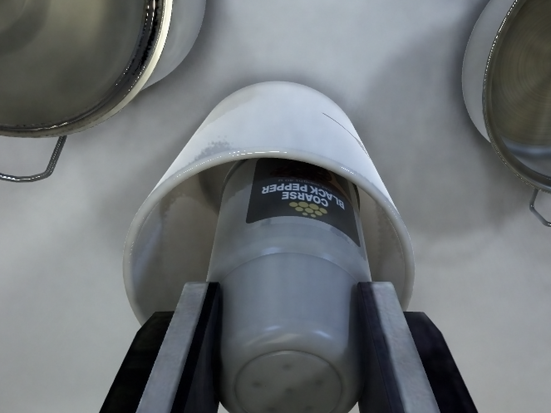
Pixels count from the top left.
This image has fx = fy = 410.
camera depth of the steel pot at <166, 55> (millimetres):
136
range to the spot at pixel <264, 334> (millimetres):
68
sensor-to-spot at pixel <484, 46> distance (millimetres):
154
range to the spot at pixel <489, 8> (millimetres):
159
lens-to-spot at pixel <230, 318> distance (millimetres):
74
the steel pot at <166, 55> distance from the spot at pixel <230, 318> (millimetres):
98
